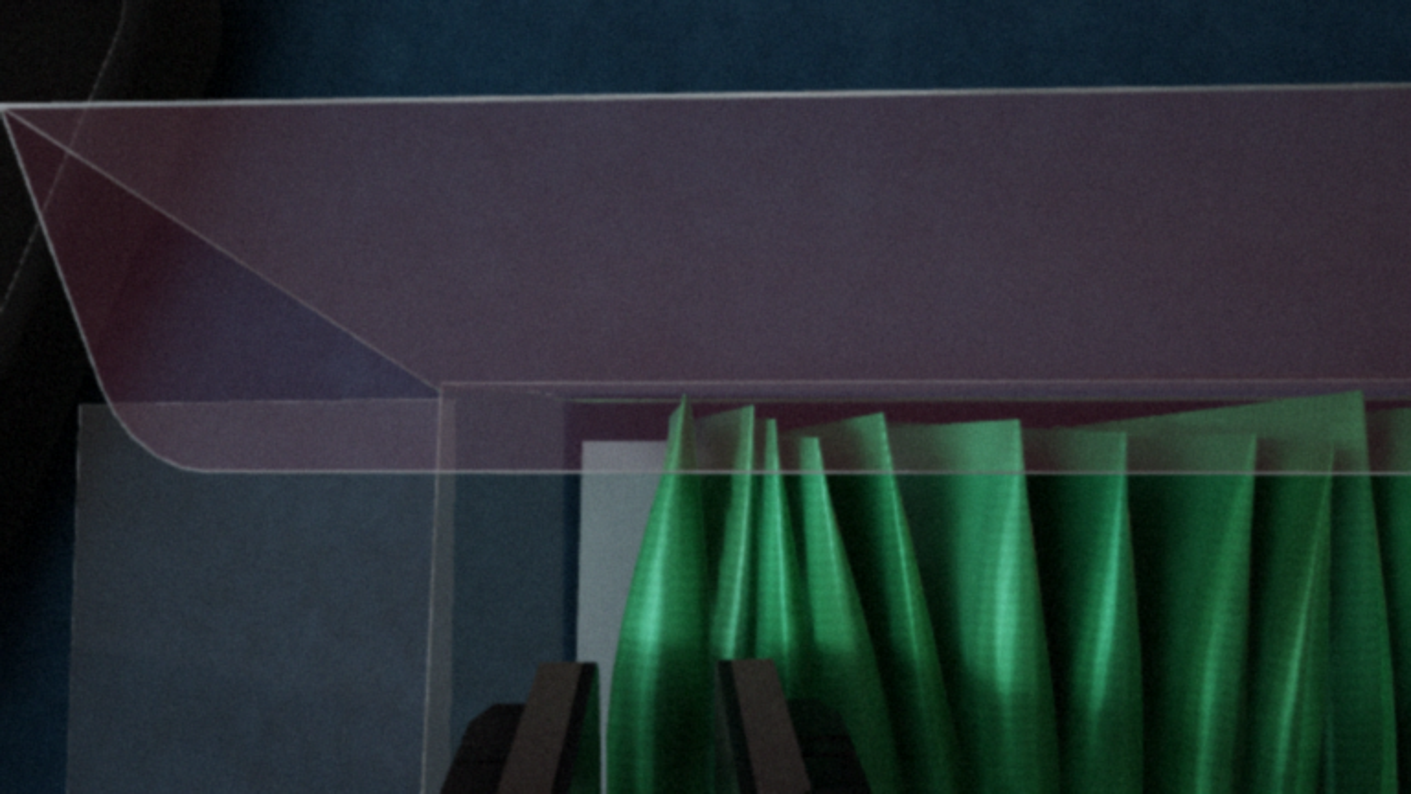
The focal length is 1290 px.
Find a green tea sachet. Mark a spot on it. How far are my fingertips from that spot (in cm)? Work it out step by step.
Where the fingertips would meet: pixel (656, 763), depth ≈ 14.9 cm
Green tea sachet: pixel (647, 748), depth ≈ 16.0 cm
Forward = object depth − fingertip depth = 16.0 − 14.9 = 1.1 cm
Right of the fingertips ≈ -0.2 cm
Down from the fingertips ≈ 0.2 cm
Total distance = √(forward² + right² + down²) = √(1.1² + (-0.2)² + 0.2²) = 1.1 cm
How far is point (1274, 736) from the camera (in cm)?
15.8
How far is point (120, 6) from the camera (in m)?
0.256
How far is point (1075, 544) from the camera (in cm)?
16.7
